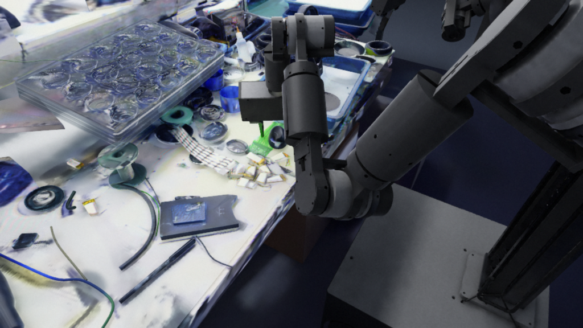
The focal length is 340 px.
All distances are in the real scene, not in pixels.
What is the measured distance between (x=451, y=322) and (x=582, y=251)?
36.9cm

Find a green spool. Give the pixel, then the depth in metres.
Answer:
(133, 177), 0.738 metres

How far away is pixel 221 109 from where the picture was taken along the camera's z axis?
92.3 centimetres

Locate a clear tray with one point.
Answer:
(97, 83)

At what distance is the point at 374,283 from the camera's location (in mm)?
1033

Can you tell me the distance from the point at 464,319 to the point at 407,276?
0.596ft

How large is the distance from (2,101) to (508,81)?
0.909 meters

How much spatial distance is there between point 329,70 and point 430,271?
2.300ft

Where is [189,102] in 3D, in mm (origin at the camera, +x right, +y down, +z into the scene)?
(-283, -171, 950)

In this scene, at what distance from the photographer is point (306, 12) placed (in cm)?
90.4

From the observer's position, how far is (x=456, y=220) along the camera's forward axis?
47.81 inches

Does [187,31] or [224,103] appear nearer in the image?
[224,103]

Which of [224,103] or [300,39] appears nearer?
[300,39]

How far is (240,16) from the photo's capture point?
1.228 metres

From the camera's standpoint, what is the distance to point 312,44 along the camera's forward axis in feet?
1.802

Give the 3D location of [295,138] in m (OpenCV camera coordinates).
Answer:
(0.006, -0.039, 0.511)

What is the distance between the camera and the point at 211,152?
78.7cm

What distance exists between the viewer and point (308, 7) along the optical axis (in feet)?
2.997

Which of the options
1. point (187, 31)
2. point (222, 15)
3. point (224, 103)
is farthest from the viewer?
point (222, 15)
